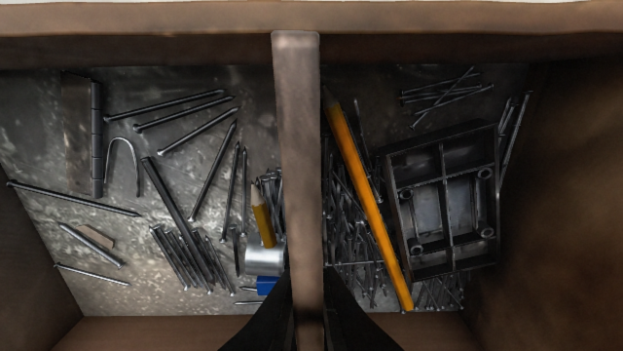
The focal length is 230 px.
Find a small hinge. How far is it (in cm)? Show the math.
Pixel: (82, 142)
Opposite edges: (81, 75), (81, 194)
Size in pixels = 194 − 75 = 119 px
Physical size ≈ 6.1 cm
Distance from the camera = focal length × physical size ÷ size in pixels = 230 × 6.1 ÷ 119 = 11.8 cm
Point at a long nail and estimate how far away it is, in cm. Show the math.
Pixel: (201, 129)
Opposite edges: (158, 155), (238, 109)
Size in pixels = √((238 − 158)² + (155 − 109)²) = 92 px
Physical size ≈ 4.6 cm
Distance from the camera = focal length × physical size ÷ size in pixels = 230 × 4.6 ÷ 92 = 11.5 cm
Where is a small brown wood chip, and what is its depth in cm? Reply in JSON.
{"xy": [86, 227], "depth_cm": 13.2}
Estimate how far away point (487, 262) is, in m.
0.12
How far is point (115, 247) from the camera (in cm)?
14.0
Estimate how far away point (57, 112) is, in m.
0.11
